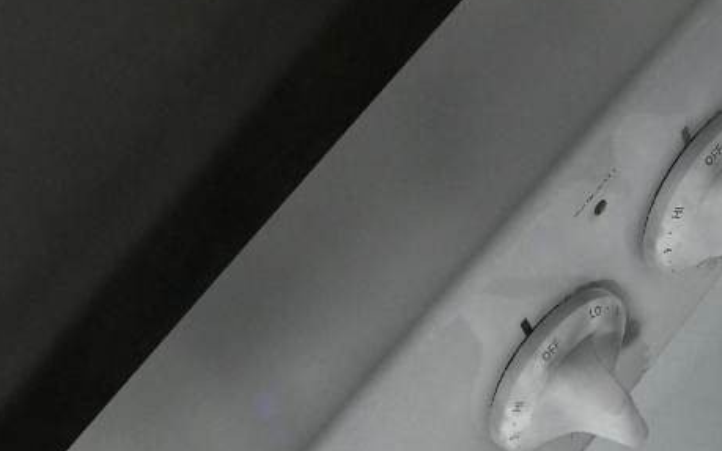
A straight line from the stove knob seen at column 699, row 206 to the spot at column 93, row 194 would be 17.6cm long.
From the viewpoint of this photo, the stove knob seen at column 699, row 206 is 46.5cm away.
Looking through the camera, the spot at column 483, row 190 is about 42.1cm away.
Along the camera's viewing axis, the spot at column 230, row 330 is 41.5cm out.
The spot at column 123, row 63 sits 39.8cm from the camera.
